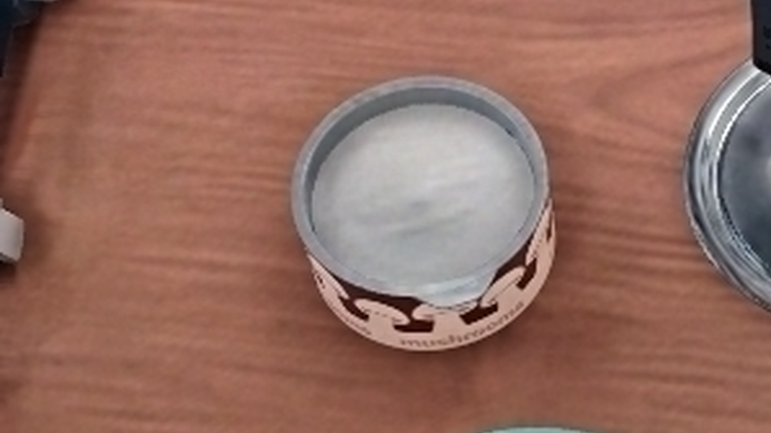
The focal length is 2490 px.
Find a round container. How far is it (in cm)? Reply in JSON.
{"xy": [385, 220], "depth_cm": 64.9}
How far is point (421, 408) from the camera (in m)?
0.645
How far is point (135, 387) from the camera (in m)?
0.652
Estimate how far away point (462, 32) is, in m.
0.712
